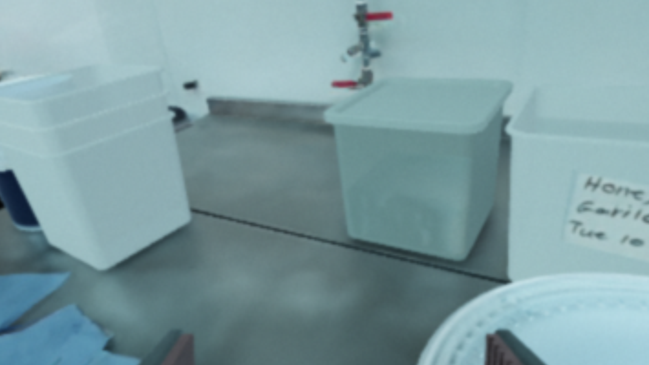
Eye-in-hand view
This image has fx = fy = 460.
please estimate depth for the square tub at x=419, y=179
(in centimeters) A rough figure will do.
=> 68 centimeters
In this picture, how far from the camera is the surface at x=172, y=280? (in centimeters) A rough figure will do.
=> 75 centimeters
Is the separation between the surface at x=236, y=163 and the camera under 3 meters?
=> yes
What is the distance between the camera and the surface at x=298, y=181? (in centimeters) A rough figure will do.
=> 105 centimeters
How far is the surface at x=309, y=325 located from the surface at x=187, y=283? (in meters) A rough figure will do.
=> 0.24 meters
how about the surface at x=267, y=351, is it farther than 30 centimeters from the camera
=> yes
